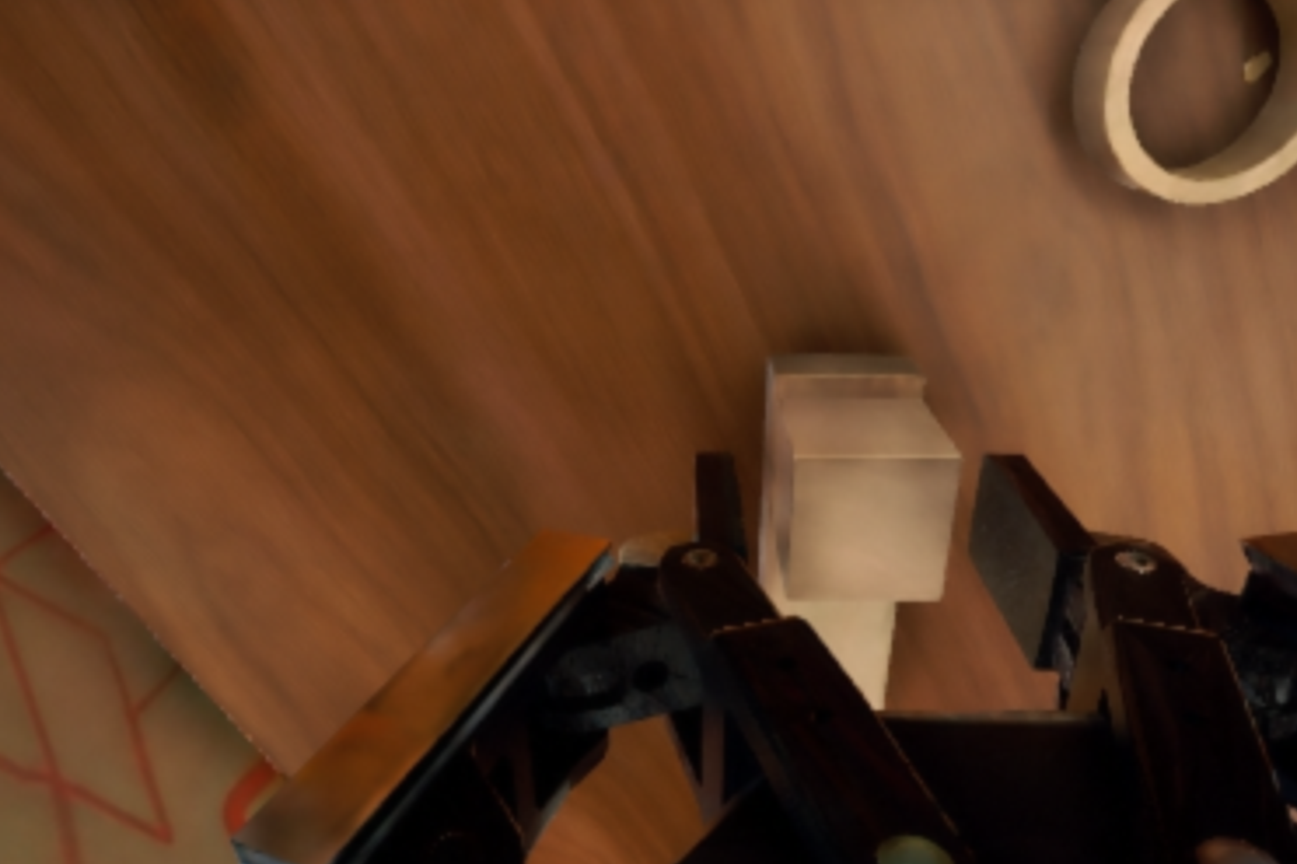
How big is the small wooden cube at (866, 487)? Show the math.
Physical span ≈ 3.8 cm
Endpoints: (866, 399), (866, 601)
Apparent span = 601 − 399 = 202 px
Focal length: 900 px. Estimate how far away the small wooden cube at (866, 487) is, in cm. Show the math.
Depth = focal length × physical span / apparent span = 900 × 3.8 / 202 = 16.9 cm
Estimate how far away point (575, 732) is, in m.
0.122
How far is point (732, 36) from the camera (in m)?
0.163
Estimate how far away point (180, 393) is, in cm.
19.5
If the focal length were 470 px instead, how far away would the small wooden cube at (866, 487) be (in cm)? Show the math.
Depth = focal length × physical span / apparent span = 470 × 3.8 / 202 = 8.8 cm
